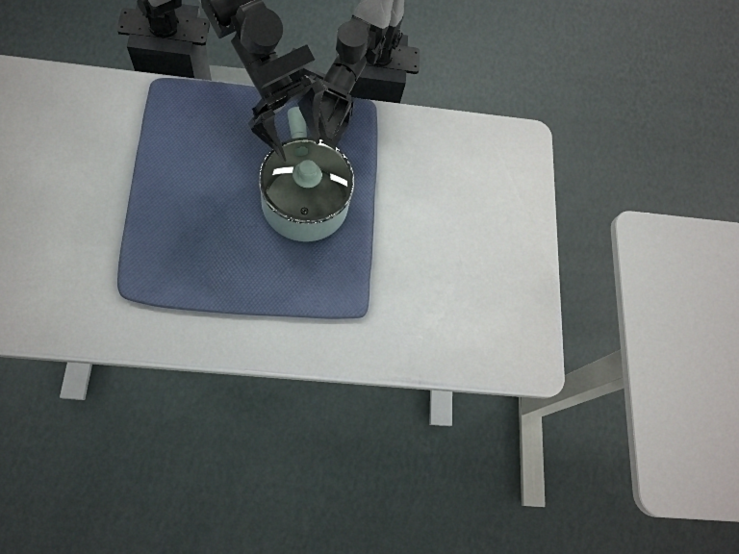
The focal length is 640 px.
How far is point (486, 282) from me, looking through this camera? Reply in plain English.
The camera is separated from point (486, 282) by 1.24 metres.
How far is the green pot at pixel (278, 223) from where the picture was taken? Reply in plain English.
The green pot at pixel (278, 223) has a depth from the camera of 1.16 metres.
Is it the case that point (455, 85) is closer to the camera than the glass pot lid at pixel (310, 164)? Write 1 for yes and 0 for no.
0
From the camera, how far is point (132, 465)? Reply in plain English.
Looking through the camera, point (132, 465) is about 1.74 metres away.
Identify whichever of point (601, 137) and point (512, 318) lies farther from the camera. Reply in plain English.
Ranking point (601, 137) and point (512, 318) by depth, the farther comes out as point (601, 137).
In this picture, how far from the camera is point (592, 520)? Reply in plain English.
From where the picture was taken, point (592, 520) is about 1.85 metres away.
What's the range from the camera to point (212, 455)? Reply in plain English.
The camera sees point (212, 455) at a depth of 1.78 metres.
